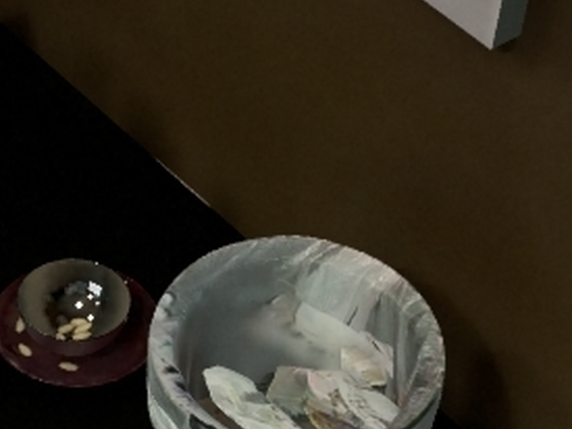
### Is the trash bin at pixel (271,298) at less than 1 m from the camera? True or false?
false

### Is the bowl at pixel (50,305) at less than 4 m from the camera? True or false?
true

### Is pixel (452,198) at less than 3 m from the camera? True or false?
true

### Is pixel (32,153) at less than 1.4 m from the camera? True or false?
false

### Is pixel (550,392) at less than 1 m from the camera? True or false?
false

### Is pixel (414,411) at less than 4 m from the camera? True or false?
true

